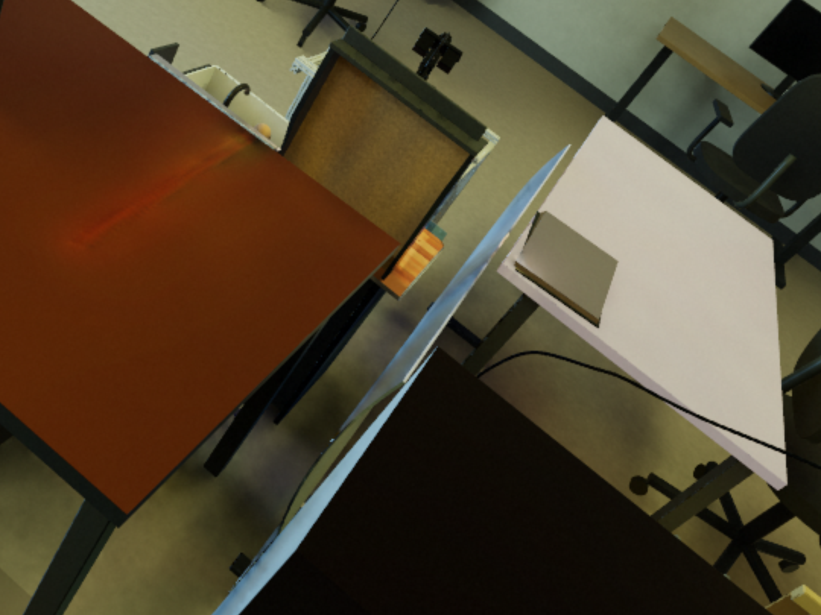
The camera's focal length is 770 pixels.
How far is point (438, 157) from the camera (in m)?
1.518
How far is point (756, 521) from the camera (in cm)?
227.4
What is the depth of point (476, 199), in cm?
333.8
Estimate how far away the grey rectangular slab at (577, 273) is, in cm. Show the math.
Actual size ≈ 21.5 cm
Opposite edges: (527, 238), (607, 294)
Size in pixels = sqrt((607 - 527)^2 + (294 - 238)^2) = 98 px
Distance = focal length * actual size / size in pixels = 770 * 21.5 / 98 = 168.9 cm
